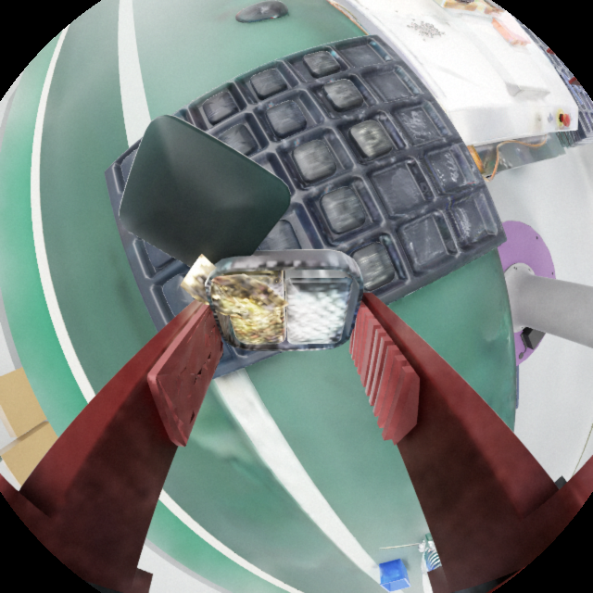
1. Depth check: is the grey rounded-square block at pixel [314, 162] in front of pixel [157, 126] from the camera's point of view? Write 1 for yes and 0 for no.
0
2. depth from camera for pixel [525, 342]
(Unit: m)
The depth of pixel [525, 342] is 0.640 meters.
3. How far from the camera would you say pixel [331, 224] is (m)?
Relative to the camera, pixel [331, 224] sits at a depth of 0.222 meters.
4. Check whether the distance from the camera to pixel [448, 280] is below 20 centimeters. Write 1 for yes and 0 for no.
0
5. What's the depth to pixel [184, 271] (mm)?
Pixel [184, 271] has a depth from the camera of 253 millimeters.
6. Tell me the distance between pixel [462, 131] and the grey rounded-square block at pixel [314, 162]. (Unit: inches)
The grey rounded-square block at pixel [314, 162] lies at a distance from pixel [462, 131] of about 9.6 inches.
